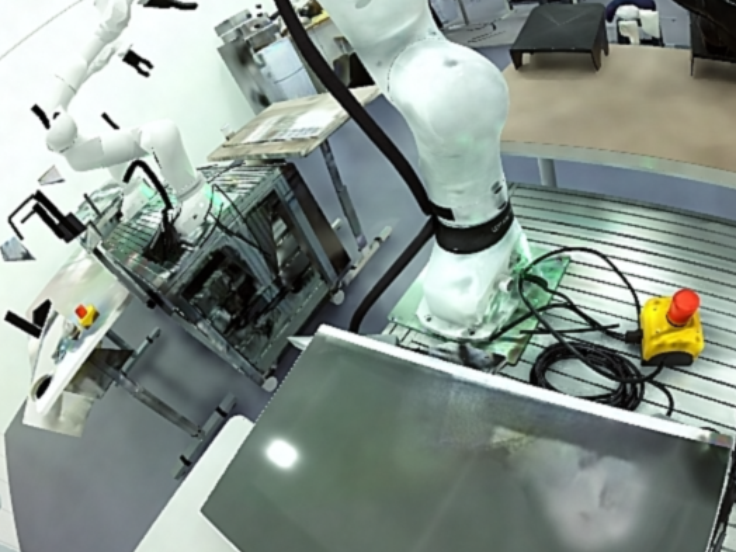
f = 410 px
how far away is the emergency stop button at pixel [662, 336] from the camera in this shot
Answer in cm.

about 41.8 centimetres

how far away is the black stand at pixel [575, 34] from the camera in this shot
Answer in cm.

about 79.8 centimetres

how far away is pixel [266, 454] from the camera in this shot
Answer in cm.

about 54.4 centimetres

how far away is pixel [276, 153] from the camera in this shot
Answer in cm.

about 138.1 centimetres

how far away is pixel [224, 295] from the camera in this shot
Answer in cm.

about 142.0 centimetres

